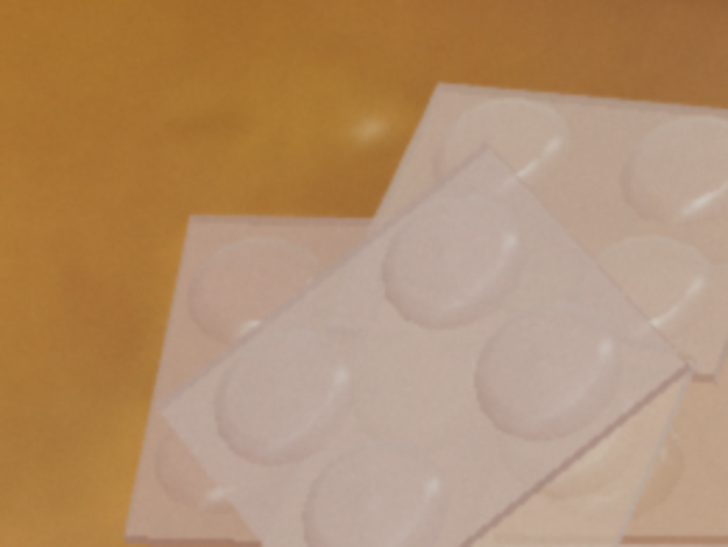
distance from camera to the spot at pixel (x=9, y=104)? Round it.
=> 13 inches.
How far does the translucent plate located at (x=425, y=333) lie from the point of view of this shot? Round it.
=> 11 inches.
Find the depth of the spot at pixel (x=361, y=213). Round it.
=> 12 inches.
